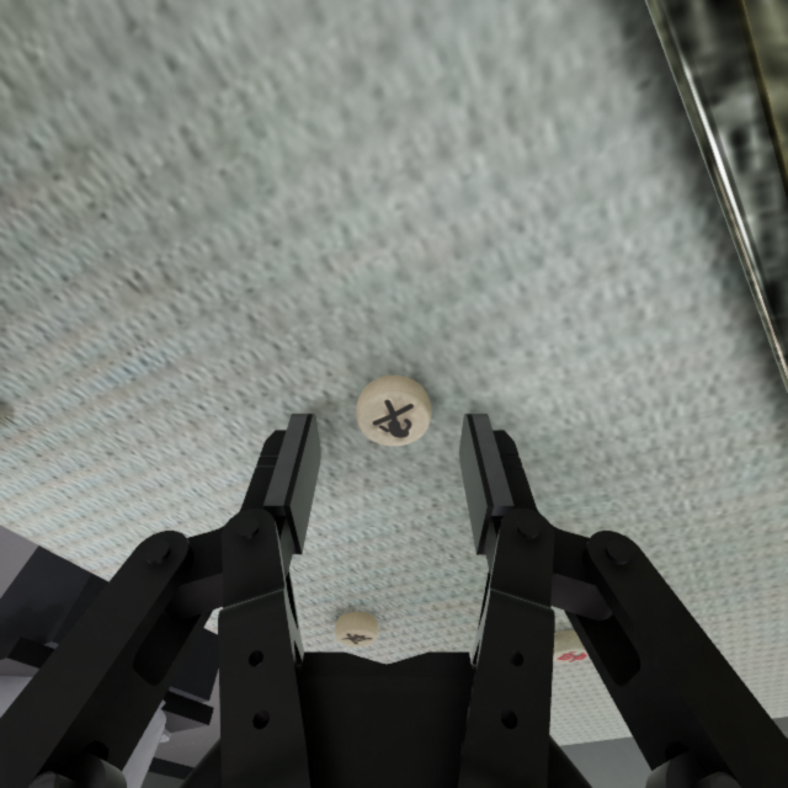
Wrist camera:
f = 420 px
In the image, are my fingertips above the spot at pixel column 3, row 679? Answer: yes
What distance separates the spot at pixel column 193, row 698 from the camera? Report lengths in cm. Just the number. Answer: 35.1
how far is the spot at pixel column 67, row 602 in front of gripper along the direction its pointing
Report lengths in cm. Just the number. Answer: 4.8
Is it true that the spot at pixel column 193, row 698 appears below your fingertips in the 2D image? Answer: yes
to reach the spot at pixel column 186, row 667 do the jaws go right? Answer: no
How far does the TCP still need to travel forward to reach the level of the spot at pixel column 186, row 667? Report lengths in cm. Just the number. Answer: 3.5
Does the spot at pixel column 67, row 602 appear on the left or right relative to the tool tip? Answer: left
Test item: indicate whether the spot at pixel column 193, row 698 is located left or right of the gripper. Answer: left
